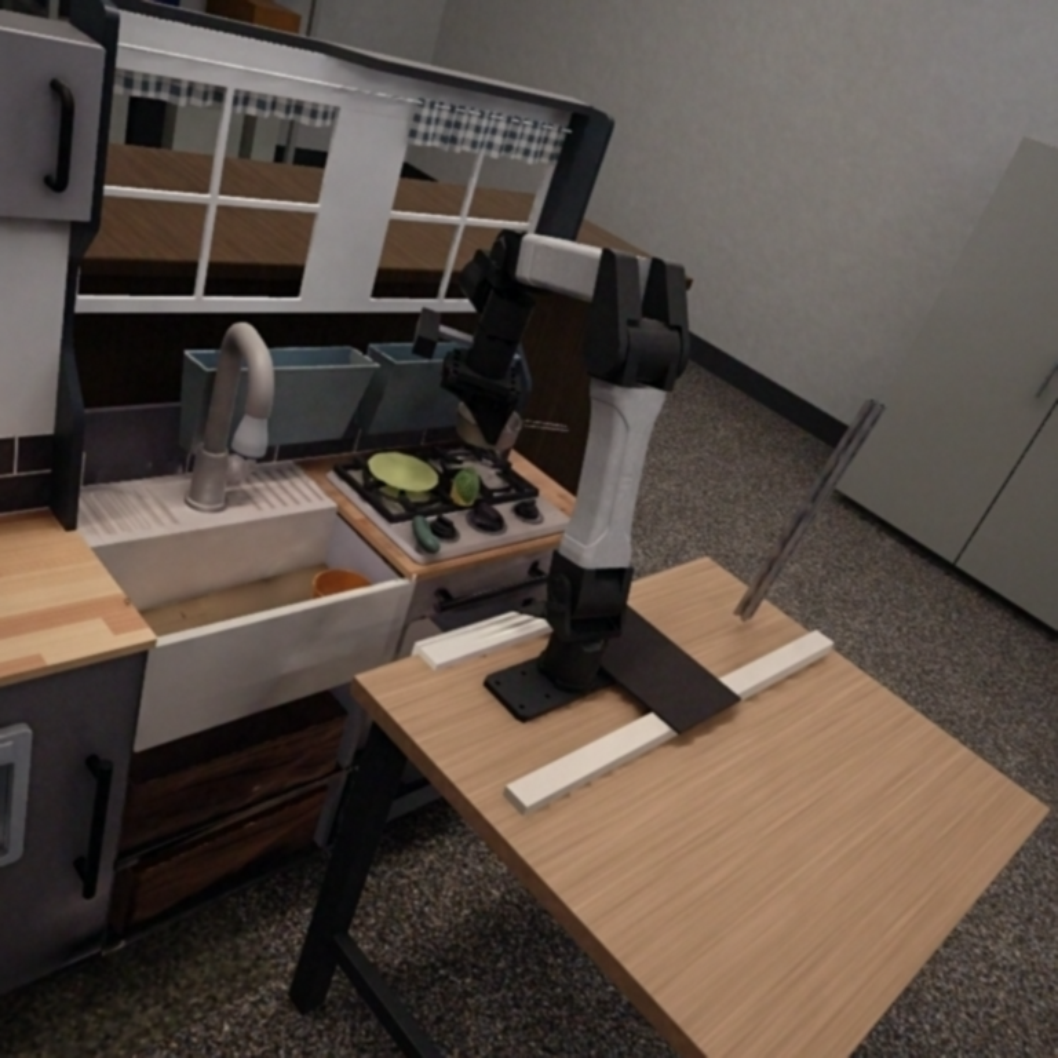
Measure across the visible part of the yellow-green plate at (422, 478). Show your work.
Actual size ≈ 9.6 cm
Opposite edges: (367, 463), (437, 480)
Size in pixels = √((437 - 367)² + (480 - 463)²) = 72 px
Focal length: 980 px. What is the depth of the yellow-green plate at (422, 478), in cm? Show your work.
Depth = focal length · actual size / size in pixels = 980 · 9.6 / 72 = 130.7 cm
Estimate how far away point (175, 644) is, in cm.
99.2
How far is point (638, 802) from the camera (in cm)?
98.6
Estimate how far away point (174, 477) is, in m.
1.216
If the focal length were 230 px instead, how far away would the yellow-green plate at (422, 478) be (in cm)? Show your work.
Depth = focal length · actual size / size in pixels = 230 · 9.6 / 72 = 30.7 cm
